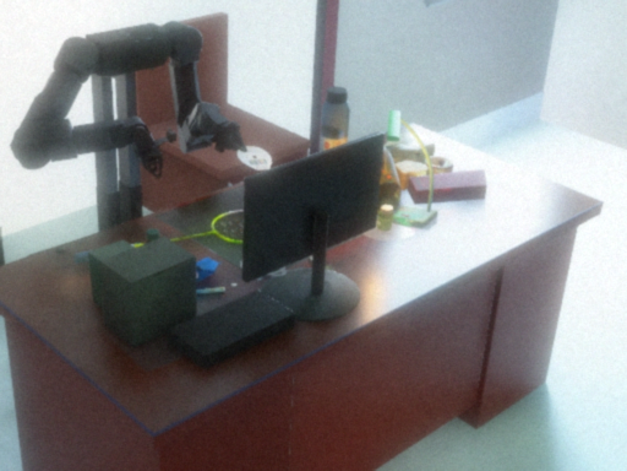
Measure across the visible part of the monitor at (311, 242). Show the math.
Physical size ~ 44.6 cm
Endpoints: (310, 321), (314, 153)
Size in pixels = sqrt((314 - 310)**2 + (321 - 153)**2) = 168 px
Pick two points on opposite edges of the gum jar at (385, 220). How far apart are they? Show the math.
Physical size ~ 8.3 cm
Endpoints: (385, 205), (385, 231)
Size in pixels = 231 - 205 = 26 px
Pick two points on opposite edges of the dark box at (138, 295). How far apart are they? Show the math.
Physical size ~ 25.0 cm
Endpoints: (103, 309), (195, 274)
Size in pixels = sqrt((195 - 103)**2 + (309 - 274)**2) = 98 px
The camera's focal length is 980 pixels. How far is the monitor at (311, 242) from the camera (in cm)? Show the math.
Distance = focal length * physical size / size in pixels = 980 * 44.6 / 168 = 260.2 cm
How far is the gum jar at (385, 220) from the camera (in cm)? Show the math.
Distance = focal length * physical size / size in pixels = 980 * 8.3 / 26 = 312.8 cm
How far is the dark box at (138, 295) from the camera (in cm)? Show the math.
Distance = focal length * physical size / size in pixels = 980 * 25.0 / 98 = 250.0 cm
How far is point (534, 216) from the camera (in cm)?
316.8
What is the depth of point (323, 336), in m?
2.51
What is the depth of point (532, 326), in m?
3.39
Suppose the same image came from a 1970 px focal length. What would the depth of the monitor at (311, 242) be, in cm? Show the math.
Distance = focal length * physical size / size in pixels = 1970 * 44.6 / 168 = 523.0 cm
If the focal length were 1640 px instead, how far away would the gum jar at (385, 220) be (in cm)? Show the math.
Distance = focal length * physical size / size in pixels = 1640 * 8.3 / 26 = 523.5 cm
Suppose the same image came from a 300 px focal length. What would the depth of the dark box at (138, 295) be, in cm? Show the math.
Distance = focal length * physical size / size in pixels = 300 * 25.0 / 98 = 76.5 cm
